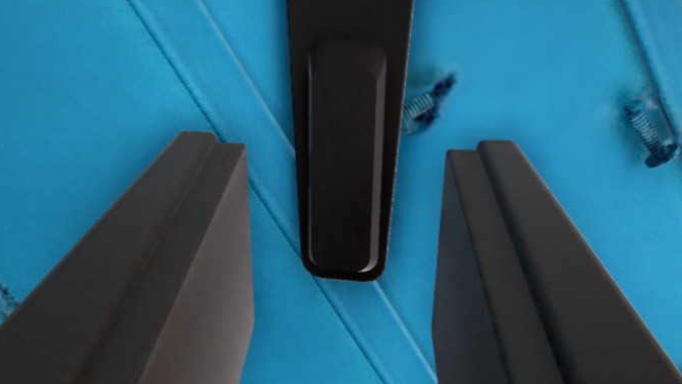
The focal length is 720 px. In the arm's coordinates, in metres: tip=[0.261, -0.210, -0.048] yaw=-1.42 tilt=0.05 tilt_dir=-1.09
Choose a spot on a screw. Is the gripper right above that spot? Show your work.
Screw: at (659, 147)
Where the gripper would land: (343, 214)
Offset right in the image ≈ 0.037 m
Offset up in the image ≈ 0.006 m
Image right, in the arm's axes = (cos(yaw), sin(yaw)) = (cos(-1.42), sin(-1.42)) = (0.150, -0.989)
Image up, in the arm's axes = (-sin(yaw), cos(yaw)) = (0.989, 0.150)
Move = offset right × image right + offset up × image up = 0.037 × (0.150, -0.989) + 0.006 × (0.989, 0.150) = (0.011, -0.036) m
New position = tip + move = (0.261, -0.210) + (0.011, -0.036) = (0.272, -0.246) m
Distance to move = √(0.011² + (-0.036)²) = 0.038 m
Lined up (within 0.02 m)? 0.038 ≥ 0.02, so no
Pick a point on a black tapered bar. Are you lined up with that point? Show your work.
Black tapered bar: at (355, 85)
Where the gripper would land: (343, 214)
Offset right in the image ≈ 0.001 m
Offset up in the image ≈ 0.015 m
Image right, in the arm's axes = (cos(yaw), sin(yaw)) = (cos(-1.42), sin(-1.42)) = (0.150, -0.989)
Image up, in the arm's axes = (-sin(yaw), cos(yaw)) = (0.989, 0.150)
Move = offset right × image right + offset up × image up = 0.001 × (0.150, -0.989) + 0.015 × (0.989, 0.150) = (0.015, 0.001) m
New position = tip + move = (0.261, -0.210) + (0.015, 0.001) = (0.276, -0.209) m
Distance to move = √(0.015² + 0.001²) = 0.015 m
Lined up (within 0.02 m)? 0.015 < 0.02, so yes
